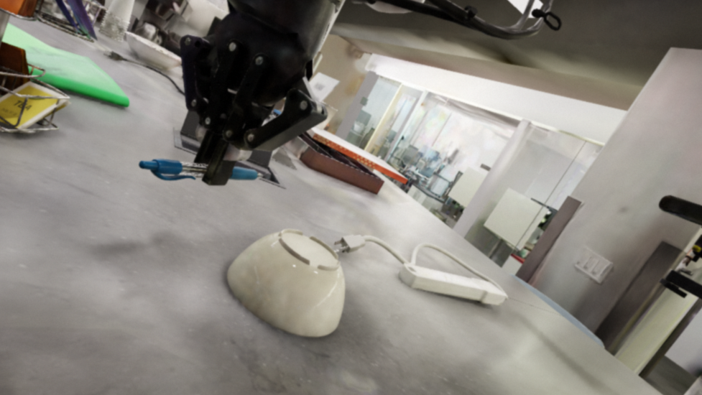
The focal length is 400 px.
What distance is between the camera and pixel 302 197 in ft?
2.739

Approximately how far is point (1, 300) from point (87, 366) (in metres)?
0.073

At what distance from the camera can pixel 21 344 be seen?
23.2 cm

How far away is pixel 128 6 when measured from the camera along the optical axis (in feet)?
4.876

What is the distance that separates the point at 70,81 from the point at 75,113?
4.37 inches

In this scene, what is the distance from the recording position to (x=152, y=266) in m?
0.362

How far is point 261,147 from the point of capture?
295 mm

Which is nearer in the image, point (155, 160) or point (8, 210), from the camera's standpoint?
point (155, 160)

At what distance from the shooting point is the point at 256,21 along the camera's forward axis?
283 millimetres

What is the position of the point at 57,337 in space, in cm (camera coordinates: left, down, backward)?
(18.2, 8.7, -24.8)

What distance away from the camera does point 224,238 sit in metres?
0.486

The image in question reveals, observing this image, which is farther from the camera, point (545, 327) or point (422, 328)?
point (545, 327)

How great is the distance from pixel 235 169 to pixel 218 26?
0.112 metres

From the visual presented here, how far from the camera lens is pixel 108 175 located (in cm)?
47.9

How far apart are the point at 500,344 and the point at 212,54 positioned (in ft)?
1.927

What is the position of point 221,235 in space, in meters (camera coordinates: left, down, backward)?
(0.157, 0.047, -0.487)
